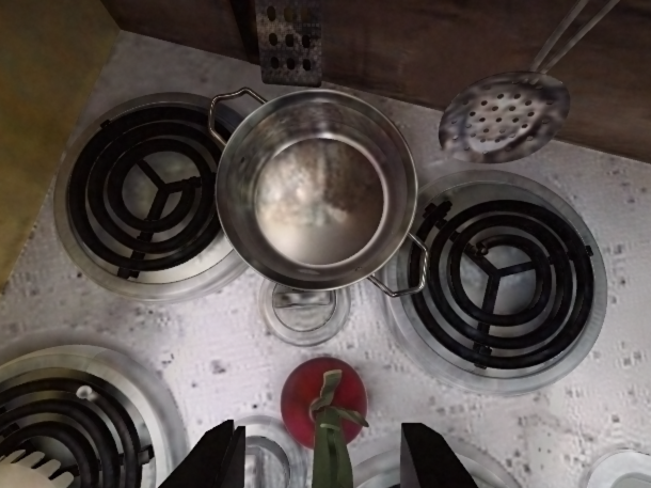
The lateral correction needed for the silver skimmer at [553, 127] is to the right.
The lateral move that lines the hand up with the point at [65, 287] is 16 cm left.
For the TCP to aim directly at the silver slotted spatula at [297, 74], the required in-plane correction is 1 cm left and 14 cm up.
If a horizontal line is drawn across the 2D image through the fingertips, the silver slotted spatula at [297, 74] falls above it.
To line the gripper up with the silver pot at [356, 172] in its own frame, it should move 2 cm right and 9 cm up.
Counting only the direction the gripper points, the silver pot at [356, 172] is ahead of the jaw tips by 10 cm.
